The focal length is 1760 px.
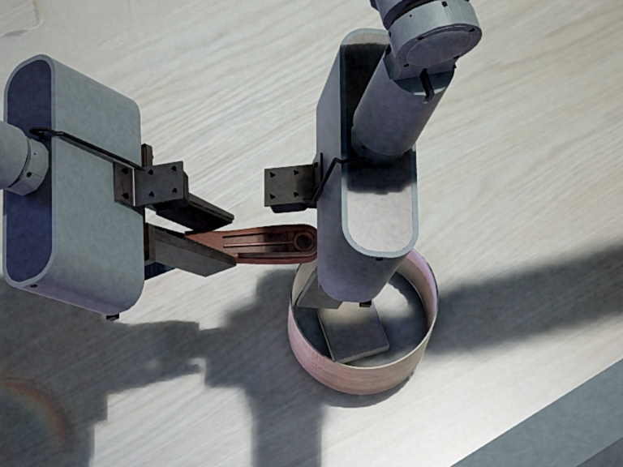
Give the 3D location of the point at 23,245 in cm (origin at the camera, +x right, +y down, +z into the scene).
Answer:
(-18.1, 0.7, 110.7)

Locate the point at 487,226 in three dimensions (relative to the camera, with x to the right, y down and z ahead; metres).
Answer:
(0.144, -0.006, 1.435)

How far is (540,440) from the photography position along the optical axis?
2.412 ft

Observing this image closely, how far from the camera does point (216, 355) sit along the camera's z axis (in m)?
1.385

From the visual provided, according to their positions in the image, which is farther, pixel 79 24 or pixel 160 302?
pixel 79 24

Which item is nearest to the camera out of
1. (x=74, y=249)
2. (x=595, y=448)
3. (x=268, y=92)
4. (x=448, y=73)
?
(x=595, y=448)

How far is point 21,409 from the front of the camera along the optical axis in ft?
4.473

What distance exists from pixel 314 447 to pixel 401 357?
10.0cm

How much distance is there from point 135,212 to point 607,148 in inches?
18.79

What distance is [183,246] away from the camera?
1.204 metres

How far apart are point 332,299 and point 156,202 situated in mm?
157

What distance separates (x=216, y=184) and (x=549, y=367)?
30.8cm

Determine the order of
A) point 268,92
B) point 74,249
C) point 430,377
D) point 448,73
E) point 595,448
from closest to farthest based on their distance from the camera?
point 595,448 → point 448,73 → point 74,249 → point 430,377 → point 268,92

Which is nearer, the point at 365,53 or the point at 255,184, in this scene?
the point at 365,53

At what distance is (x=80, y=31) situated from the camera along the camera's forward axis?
1497 millimetres

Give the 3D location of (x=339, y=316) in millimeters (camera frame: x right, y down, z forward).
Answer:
(22, 66, 1389)

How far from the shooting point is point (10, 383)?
1372 mm

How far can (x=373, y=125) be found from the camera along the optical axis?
1.052m

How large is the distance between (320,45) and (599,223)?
0.280m

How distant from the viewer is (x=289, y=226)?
4.157ft

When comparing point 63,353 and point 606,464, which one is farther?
point 63,353

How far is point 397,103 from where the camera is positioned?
3.342 feet

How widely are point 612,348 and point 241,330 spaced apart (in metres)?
0.294
